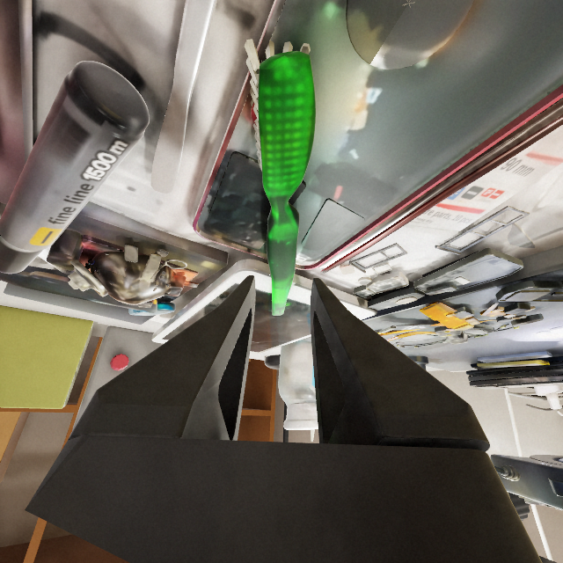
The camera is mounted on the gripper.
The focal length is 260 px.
What's the range from the camera to pixel (52, 199)? Use cm. Number only. 8.9
the depth at the green brush at (288, 111)? Use cm. Number only. 6.7
Find the depth of the grey marker pen at (37, 212). Use cm. Number only. 9.5
How far is pixel (52, 199) away from pixel (52, 374)? Use cm. Number only. 32.1
Between pixel (10, 256) and pixel (52, 374), which is further from where the shot was taken? pixel (52, 374)
